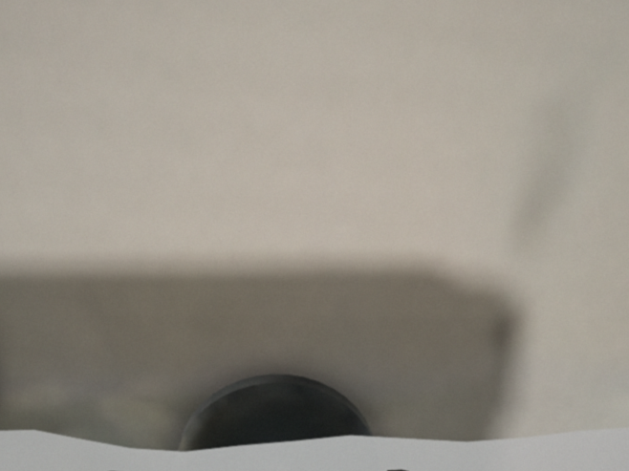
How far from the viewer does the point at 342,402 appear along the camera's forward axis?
3.63 inches

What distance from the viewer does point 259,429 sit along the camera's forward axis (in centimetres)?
9.2

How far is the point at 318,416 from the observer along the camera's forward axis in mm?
92

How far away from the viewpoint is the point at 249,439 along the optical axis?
0.303 ft

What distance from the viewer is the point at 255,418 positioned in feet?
0.30

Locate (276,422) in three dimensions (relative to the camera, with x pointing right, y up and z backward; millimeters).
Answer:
(-5, -24, -92)

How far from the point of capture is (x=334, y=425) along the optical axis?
9.2 centimetres

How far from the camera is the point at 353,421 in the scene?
0.09 meters

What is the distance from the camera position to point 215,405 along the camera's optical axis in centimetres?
9.1

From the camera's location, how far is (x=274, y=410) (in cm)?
9.1

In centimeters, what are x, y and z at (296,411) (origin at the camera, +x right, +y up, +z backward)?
(-0.2, -2.2, -9.1)
